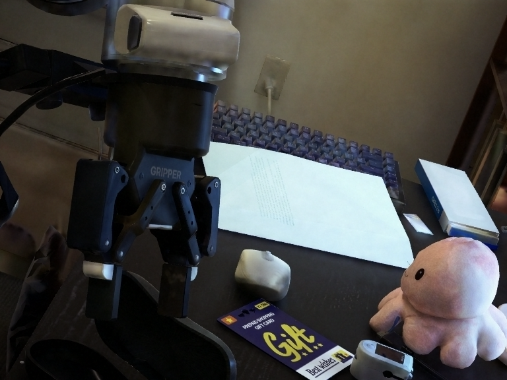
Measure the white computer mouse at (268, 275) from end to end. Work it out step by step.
Real size ~ 6.3 cm
Edges: (237, 265), (289, 283)
Size in the image = sqrt((289 - 237)**2 + (283 - 265)**2) = 55 px
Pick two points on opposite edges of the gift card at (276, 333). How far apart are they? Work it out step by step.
Real size ~ 13.4 cm
Edges: (236, 309), (339, 372)
Size in the image = sqrt((339 - 236)**2 + (372 - 309)**2) = 121 px
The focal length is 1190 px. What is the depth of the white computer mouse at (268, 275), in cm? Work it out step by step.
Depth = focal length * real size / size in the image = 1190 * 6.3 / 55 = 136.3 cm
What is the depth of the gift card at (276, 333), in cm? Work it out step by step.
Depth = focal length * real size / size in the image = 1190 * 13.4 / 121 = 131.8 cm
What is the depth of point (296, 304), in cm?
135.7
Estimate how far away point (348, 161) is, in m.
1.736
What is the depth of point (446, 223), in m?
1.709
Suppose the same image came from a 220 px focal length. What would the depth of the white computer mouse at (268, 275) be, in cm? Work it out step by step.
Depth = focal length * real size / size in the image = 220 * 6.3 / 55 = 25.2 cm
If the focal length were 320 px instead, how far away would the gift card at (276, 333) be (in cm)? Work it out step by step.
Depth = focal length * real size / size in the image = 320 * 13.4 / 121 = 35.4 cm
